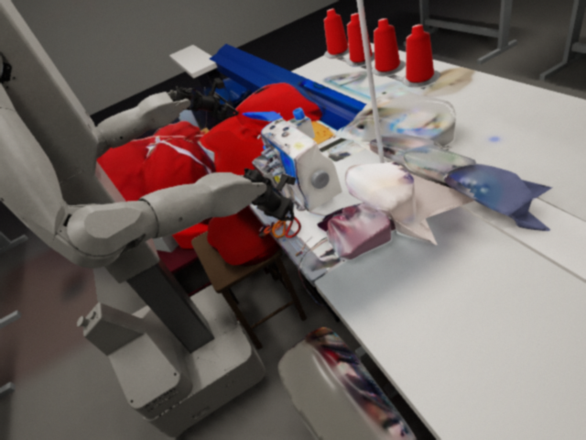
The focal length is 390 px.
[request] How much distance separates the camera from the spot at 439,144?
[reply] 143 centimetres
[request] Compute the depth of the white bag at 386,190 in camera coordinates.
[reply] 116 centimetres
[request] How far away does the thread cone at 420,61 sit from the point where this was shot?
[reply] 94 centimetres
